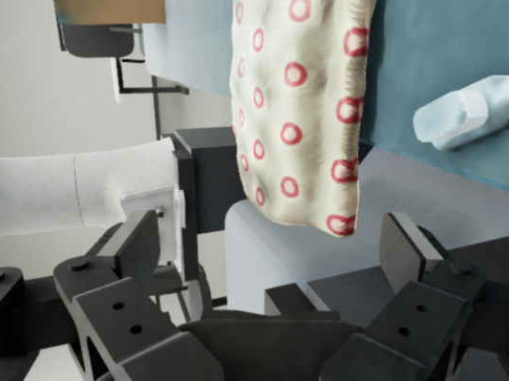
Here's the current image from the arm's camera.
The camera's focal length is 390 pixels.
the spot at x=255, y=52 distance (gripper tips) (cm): 8.9
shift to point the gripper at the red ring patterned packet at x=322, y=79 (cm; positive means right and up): 2.3, 5.4
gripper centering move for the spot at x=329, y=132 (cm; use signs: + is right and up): 2.7, 3.1
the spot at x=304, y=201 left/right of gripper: right
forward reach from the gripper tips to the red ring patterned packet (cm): 3.7
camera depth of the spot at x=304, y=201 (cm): 19.1
